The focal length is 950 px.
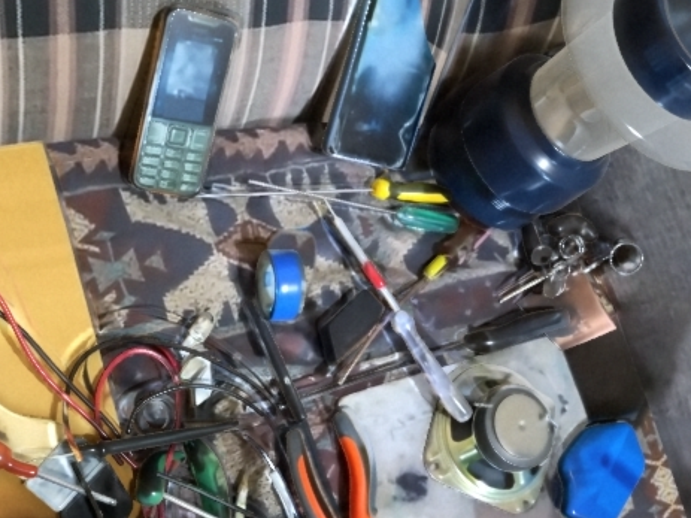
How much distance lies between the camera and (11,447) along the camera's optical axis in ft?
1.754

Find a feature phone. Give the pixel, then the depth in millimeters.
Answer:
(187, 51), 612 millimeters

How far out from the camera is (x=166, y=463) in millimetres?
574

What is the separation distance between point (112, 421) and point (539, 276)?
36.0 cm

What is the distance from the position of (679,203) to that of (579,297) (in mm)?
103

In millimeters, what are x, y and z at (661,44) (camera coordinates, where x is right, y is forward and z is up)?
(189, 585, 127)

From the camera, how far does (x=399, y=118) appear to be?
71.4 cm

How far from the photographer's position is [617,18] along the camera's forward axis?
23.85 inches

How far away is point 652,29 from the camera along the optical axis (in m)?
0.587

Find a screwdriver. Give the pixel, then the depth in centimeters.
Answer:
[429, 364], 67.0 centimeters

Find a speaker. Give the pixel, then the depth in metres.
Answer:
(455, 457), 0.678 metres

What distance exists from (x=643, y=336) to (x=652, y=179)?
4.96 inches

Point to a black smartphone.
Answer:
(376, 48)

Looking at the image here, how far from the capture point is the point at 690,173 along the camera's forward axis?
72.6 cm

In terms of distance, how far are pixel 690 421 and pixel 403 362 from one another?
0.814 feet

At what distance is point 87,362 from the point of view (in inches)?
22.64

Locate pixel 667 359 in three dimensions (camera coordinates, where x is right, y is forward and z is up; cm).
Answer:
(25.6, 76.3, -8.1)

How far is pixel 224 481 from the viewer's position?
593 mm
